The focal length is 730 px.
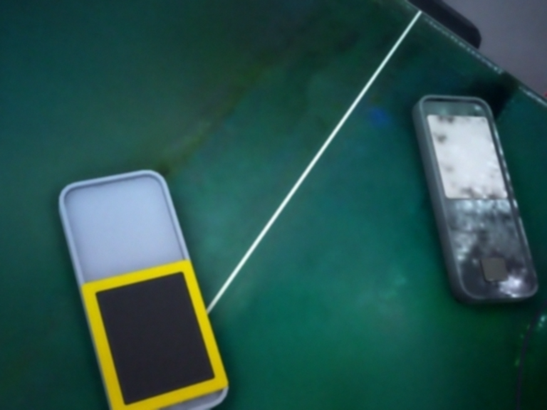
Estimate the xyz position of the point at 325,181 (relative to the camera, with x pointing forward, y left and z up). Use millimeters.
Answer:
(385, -27, 13)

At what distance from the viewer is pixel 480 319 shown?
37.8 centimetres

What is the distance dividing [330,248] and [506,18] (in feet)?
4.479

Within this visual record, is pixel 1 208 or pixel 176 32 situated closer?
pixel 1 208

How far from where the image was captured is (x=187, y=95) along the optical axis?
0.383 m

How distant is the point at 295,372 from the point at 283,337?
0.017m

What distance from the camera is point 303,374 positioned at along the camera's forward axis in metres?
0.339

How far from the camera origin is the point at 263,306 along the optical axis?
1.139ft

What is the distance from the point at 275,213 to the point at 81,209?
0.096 metres

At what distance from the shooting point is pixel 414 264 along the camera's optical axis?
0.380 m

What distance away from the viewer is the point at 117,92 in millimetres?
371

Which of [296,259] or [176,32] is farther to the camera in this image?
[176,32]

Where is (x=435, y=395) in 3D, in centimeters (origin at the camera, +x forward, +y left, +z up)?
(35.4, -7.9, -9.3)

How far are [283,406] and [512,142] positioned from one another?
0.707ft

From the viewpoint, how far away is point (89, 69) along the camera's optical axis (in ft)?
1.221

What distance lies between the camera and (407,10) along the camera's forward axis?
453 millimetres

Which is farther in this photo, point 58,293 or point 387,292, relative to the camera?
point 387,292
